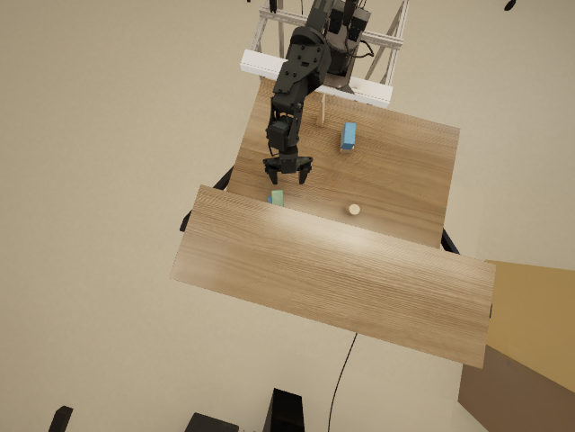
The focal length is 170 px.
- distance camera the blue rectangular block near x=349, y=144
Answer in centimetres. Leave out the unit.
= 45.3
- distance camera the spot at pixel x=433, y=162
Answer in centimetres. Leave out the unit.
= 50.7
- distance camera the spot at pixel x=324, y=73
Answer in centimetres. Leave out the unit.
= 24.0
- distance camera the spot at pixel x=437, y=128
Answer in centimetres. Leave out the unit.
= 51.9
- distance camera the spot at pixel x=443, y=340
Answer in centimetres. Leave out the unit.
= 32.8
